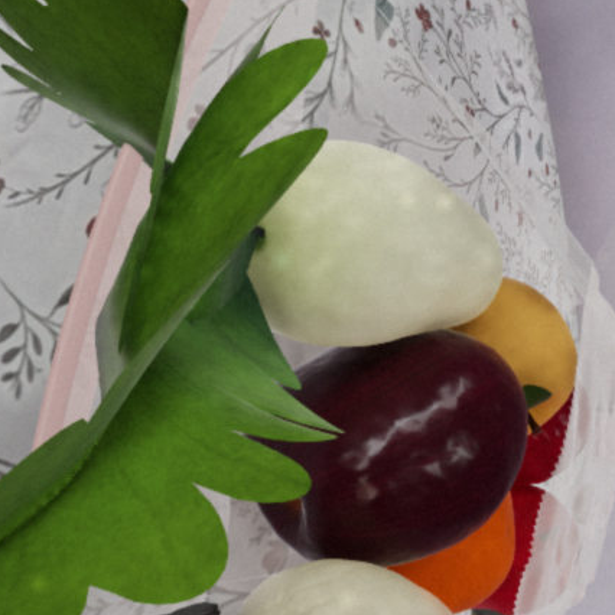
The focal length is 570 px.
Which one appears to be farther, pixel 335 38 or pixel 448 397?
pixel 335 38

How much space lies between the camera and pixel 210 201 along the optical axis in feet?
0.163

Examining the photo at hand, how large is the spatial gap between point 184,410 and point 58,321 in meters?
0.123

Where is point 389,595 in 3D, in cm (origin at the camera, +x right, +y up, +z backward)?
(1.7, -6.6, -11.8)

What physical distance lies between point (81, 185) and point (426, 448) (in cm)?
12.4

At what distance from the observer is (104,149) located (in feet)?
0.541

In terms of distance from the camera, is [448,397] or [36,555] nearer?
[36,555]

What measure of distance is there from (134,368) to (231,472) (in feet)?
0.037

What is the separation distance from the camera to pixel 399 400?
149 millimetres

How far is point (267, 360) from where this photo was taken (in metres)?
0.083

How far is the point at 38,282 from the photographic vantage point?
5.94 inches

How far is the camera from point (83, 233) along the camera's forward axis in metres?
0.161

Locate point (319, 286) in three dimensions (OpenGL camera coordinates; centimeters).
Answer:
(0.2, 0.4, -10.8)

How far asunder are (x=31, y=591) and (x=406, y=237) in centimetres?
10.6

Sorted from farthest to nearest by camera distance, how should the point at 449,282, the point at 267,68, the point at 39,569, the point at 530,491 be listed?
the point at 530,491
the point at 449,282
the point at 267,68
the point at 39,569

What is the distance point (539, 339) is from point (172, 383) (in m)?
0.179

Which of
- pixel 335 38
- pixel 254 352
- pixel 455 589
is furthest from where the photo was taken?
pixel 335 38

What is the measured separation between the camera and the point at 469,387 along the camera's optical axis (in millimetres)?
154

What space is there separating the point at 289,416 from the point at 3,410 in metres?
0.120

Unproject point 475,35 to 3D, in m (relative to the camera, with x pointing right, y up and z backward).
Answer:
(0.121, 0.198, -0.368)

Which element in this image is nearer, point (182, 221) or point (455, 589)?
point (182, 221)

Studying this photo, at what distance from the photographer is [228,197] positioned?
0.049 metres

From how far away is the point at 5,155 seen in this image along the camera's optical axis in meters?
0.141
